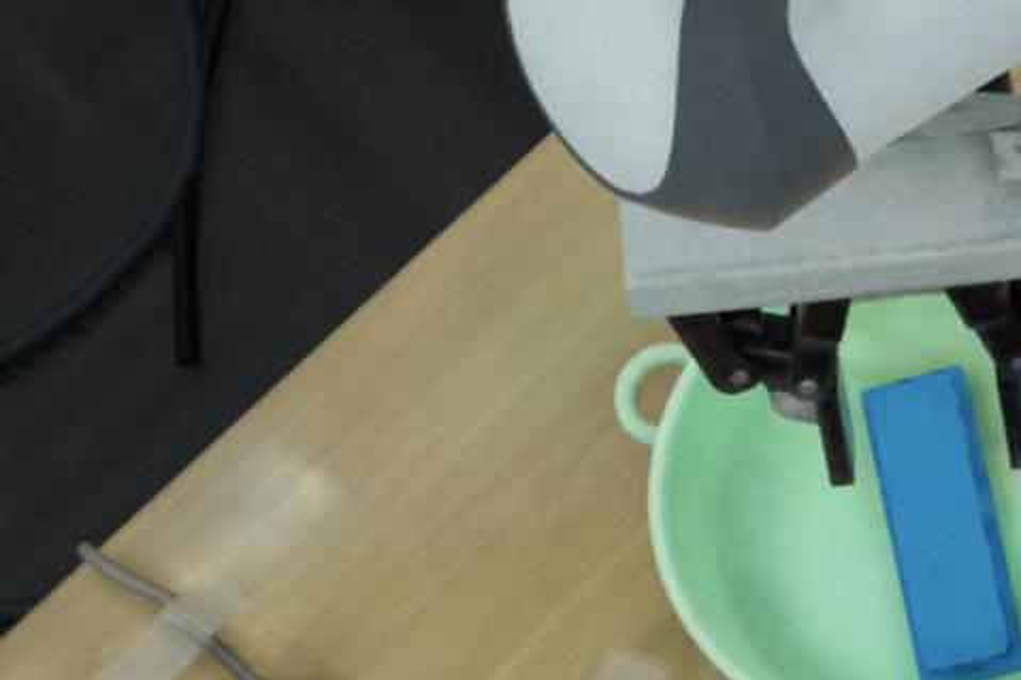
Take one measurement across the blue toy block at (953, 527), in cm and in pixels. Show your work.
True size ≈ 3.3 cm
Endpoints: (891, 541), (997, 518)
Size in pixels = √((997 − 891)² + (541 − 518)²) = 108 px
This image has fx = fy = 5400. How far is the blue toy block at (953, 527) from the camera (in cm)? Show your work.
Depth = focal length × true size ÷ size in pixels = 5400 × 3.3 ÷ 108 = 165.0 cm
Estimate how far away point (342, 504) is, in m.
1.672
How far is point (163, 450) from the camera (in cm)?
253.3
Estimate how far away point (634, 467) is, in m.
1.653
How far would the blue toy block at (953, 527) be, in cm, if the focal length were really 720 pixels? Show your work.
Depth = focal length × true size ÷ size in pixels = 720 × 3.3 ÷ 108 = 22.0 cm
